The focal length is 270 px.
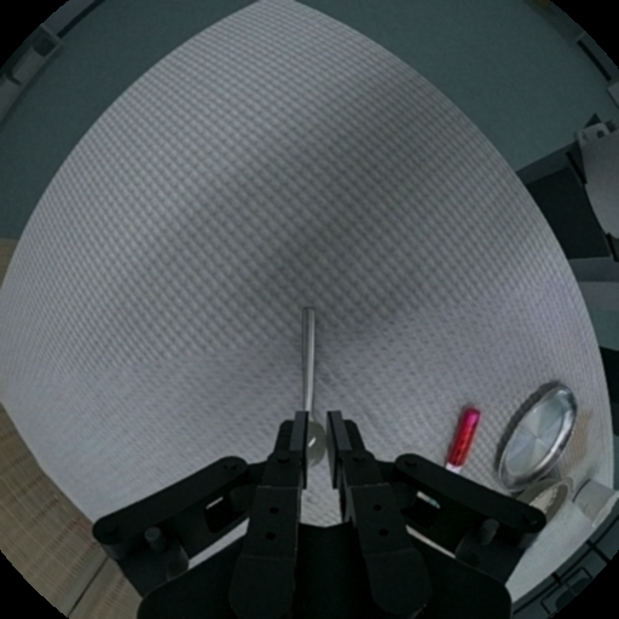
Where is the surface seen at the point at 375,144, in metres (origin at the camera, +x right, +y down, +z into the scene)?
(0.054, -0.134, 0.187)

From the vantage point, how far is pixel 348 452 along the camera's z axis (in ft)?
0.29

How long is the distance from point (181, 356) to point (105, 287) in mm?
99

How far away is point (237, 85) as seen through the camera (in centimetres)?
18.1

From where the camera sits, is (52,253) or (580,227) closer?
(52,253)

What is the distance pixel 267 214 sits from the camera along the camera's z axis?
0.630 ft

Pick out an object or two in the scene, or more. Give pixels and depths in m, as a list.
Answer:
- silver metal plate [544,444]: 0.214 m
- gray spoon [308,323]: 0.196 m
- metal bowl [539,491]: 0.192 m

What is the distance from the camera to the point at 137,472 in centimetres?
21.2

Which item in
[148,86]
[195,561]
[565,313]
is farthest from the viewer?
[195,561]

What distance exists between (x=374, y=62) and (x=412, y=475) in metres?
0.31

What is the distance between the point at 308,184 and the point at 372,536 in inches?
8.15

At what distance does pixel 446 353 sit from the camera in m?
0.20

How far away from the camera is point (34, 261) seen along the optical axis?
192 millimetres

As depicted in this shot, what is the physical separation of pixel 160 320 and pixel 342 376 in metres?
0.15

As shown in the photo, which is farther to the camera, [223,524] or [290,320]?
[290,320]

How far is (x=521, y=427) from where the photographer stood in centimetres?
21.0

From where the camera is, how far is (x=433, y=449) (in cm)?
21.0

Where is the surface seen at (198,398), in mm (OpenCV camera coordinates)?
(-92, 74, 204)
